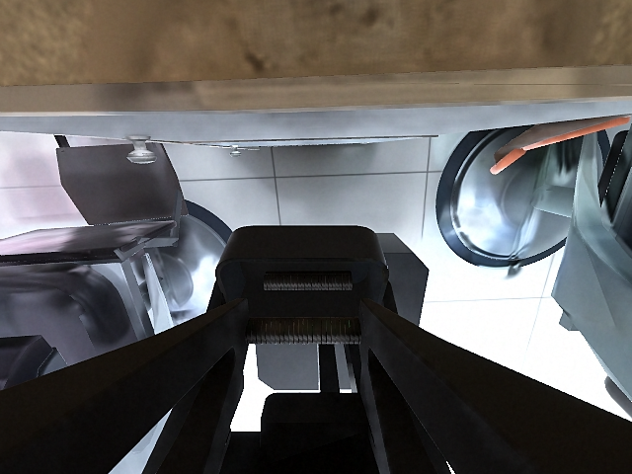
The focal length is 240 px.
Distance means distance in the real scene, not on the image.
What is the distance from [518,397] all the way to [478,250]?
1209mm

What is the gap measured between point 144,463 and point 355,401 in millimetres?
567

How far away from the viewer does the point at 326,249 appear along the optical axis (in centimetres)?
7.9

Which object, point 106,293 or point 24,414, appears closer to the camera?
point 24,414

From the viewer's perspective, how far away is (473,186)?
0.925m

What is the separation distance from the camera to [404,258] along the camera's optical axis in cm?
80.4

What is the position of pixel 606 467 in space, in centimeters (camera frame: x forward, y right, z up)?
(1.7, 2.1, -1.6)

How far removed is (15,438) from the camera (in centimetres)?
2.0

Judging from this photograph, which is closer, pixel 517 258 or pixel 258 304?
pixel 258 304

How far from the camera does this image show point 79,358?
46.4 cm

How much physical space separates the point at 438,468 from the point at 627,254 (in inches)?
26.15

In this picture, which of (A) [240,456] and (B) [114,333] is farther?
(B) [114,333]

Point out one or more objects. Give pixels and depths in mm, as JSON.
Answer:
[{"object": "dark ribbed rod", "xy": [282, 325], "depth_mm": 74}]

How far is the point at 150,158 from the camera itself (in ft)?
0.714

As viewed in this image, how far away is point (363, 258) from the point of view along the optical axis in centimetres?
7.6

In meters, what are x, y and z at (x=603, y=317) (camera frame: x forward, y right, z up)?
(0.447, 0.527, -0.147)

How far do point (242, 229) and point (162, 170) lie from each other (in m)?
0.879

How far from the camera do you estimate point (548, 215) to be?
3.024 feet
